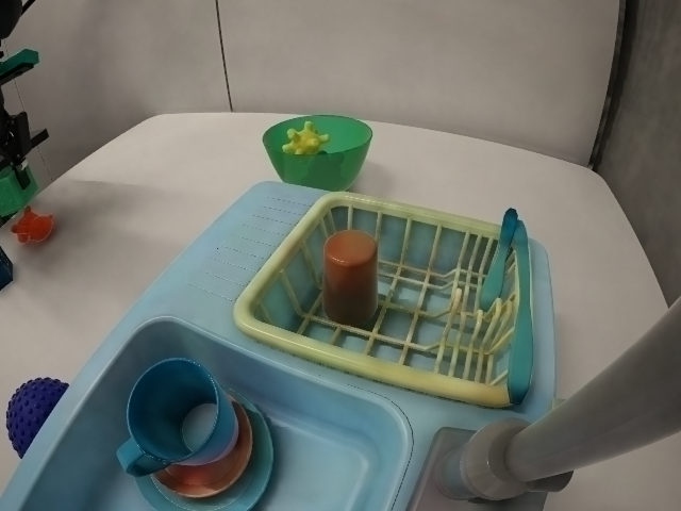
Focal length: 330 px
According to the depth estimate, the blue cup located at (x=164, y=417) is 15.5 centimetres from the camera.
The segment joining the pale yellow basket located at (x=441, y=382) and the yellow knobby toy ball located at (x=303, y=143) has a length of 38.3 centimetres.
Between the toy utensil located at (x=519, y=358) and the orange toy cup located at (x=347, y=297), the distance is 11.3 centimetres.
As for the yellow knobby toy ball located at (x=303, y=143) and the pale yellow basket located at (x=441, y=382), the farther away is the yellow knobby toy ball.
